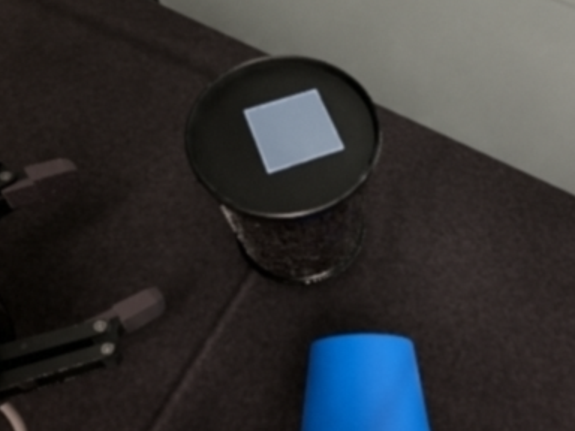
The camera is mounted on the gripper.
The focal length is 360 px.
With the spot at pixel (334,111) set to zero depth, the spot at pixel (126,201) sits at 4.2 inches.
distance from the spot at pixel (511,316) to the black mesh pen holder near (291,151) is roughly 6.8 inches
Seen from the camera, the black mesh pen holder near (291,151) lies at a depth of 6.4 inches.
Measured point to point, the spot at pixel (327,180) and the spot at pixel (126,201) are 6.9 inches apart.
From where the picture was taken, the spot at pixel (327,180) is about 6.1 inches away.
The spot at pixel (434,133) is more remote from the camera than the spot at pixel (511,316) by 2.6 inches.
